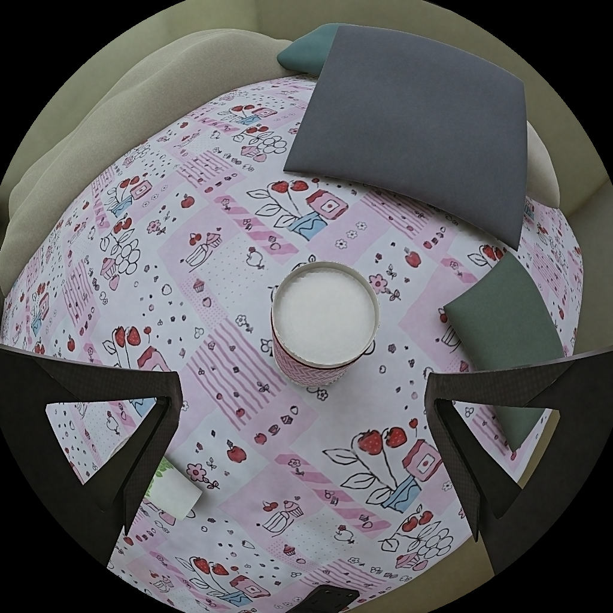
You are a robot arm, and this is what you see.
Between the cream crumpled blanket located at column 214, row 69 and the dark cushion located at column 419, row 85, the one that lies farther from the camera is the cream crumpled blanket.
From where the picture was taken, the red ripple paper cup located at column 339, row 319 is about twelve centimetres away.
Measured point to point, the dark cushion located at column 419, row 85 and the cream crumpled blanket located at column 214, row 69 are sixty-three centimetres apart.
